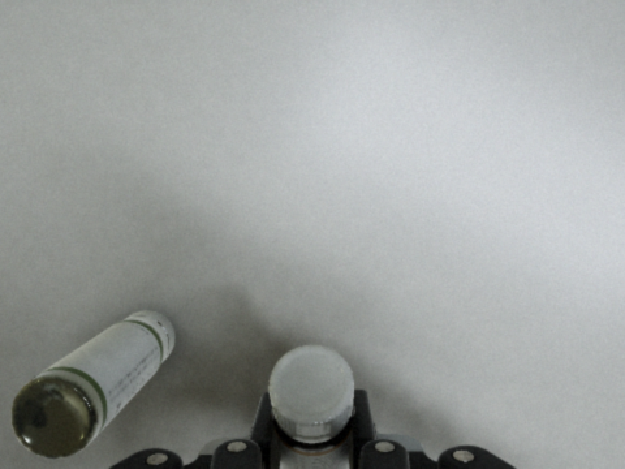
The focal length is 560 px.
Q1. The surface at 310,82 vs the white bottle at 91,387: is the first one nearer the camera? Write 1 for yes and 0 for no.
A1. 0

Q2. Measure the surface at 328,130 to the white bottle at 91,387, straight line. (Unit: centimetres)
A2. 12.4

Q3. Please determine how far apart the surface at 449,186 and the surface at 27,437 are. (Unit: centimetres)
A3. 16.5

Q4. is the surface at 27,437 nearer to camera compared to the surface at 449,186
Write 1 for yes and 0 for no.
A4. 1

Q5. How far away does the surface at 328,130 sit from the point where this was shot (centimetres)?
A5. 22.0

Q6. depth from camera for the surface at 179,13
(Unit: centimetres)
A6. 21.8

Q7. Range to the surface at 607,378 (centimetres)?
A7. 22.6

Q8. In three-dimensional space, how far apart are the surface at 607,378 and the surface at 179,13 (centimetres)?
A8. 22.5

